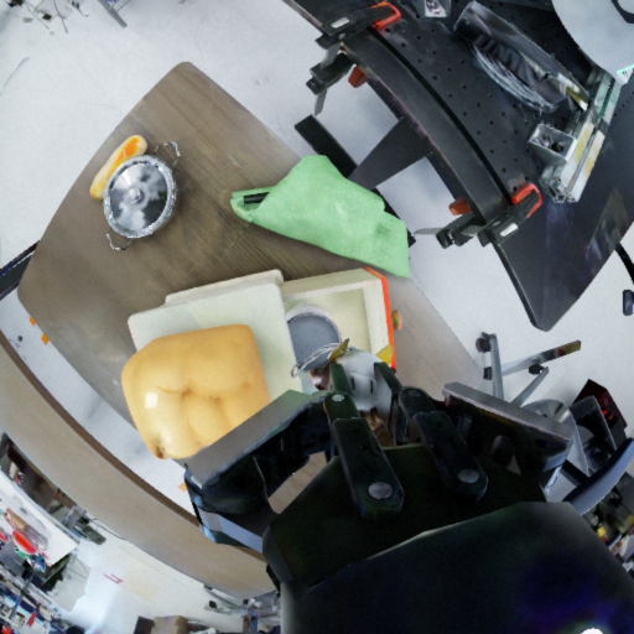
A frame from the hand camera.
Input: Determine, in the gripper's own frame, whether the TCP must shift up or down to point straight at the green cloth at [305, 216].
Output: Up
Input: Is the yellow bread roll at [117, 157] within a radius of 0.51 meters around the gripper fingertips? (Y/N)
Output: Y
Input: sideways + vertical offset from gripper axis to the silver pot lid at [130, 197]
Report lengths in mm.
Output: Left by 222 millimeters, then up by 135 millimeters
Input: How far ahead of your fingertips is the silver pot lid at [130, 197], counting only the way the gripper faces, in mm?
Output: 177 millimeters
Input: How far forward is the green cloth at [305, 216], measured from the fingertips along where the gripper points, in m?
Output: 0.187 meters
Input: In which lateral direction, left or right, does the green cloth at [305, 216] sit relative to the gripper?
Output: Left
